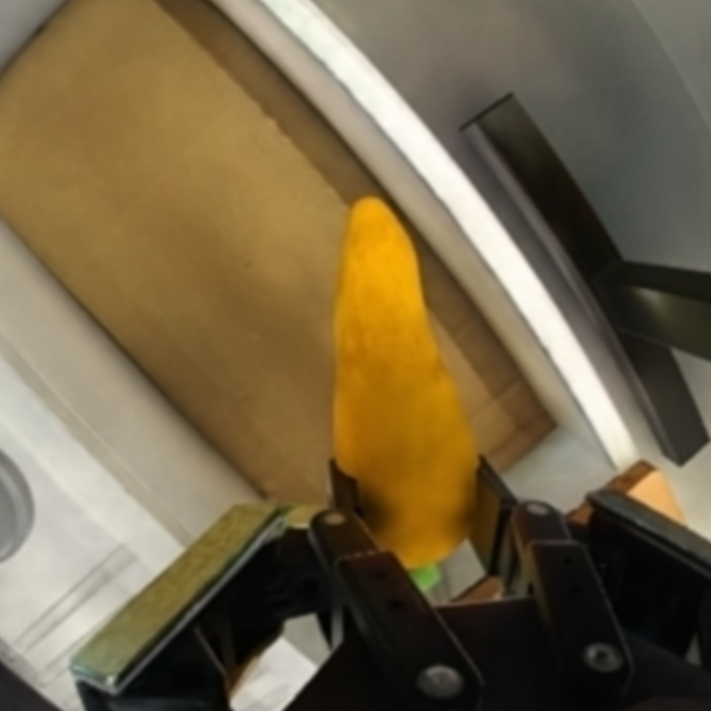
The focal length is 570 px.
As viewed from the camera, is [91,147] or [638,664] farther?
[91,147]

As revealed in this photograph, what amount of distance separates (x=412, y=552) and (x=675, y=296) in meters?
0.514

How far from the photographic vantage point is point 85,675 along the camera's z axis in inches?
2.61

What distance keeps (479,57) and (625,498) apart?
2.429 feet

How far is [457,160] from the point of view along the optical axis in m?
0.729

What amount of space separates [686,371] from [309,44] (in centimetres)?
86.3

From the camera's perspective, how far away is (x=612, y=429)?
0.689 ft

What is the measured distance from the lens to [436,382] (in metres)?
0.151

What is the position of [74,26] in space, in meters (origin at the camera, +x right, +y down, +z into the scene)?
(-0.130, -0.167, 0.223)

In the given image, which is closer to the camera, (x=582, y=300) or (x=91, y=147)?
(x=91, y=147)

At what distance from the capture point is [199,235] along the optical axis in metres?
0.253

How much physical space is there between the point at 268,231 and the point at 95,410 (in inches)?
4.32

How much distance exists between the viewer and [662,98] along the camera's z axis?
0.734m

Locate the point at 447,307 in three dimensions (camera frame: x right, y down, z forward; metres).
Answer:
(0.043, -0.023, 0.265)

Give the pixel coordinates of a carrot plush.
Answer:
[391,345]

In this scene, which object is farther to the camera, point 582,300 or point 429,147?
point 582,300

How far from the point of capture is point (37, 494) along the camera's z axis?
7.07 inches

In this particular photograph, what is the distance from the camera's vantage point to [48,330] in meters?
0.223
